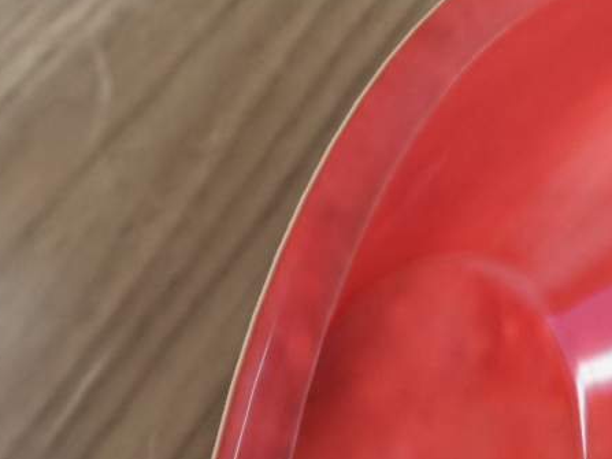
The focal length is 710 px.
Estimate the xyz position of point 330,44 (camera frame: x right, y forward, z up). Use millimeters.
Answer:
(4, 130, 33)

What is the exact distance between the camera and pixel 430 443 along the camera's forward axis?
5.18 inches

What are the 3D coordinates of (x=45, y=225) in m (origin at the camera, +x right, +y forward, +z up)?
(-0.037, 0.099, 0.001)

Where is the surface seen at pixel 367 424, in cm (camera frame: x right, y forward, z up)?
(1.0, 12.2, -3.3)

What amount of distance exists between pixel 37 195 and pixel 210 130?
31 mm

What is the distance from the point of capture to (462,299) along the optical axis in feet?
0.462

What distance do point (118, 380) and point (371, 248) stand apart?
0.045 meters

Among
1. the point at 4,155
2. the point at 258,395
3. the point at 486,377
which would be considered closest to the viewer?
the point at 258,395

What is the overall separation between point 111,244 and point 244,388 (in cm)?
6.0

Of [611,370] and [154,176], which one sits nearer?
[154,176]

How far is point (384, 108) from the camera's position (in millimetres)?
62

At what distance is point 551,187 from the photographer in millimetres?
138

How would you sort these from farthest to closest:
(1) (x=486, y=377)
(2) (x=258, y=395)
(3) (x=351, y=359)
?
(1) (x=486, y=377) > (3) (x=351, y=359) > (2) (x=258, y=395)

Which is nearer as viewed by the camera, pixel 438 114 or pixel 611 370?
pixel 438 114

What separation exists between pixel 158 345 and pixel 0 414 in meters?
0.026

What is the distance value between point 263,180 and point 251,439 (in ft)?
0.246

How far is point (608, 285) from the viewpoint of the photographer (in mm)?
154

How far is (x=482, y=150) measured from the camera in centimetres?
12.0

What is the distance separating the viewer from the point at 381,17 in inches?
5.41

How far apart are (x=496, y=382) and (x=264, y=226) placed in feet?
0.192

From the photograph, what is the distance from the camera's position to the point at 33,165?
97 mm

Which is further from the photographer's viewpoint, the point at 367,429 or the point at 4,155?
the point at 367,429

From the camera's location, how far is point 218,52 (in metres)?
0.116
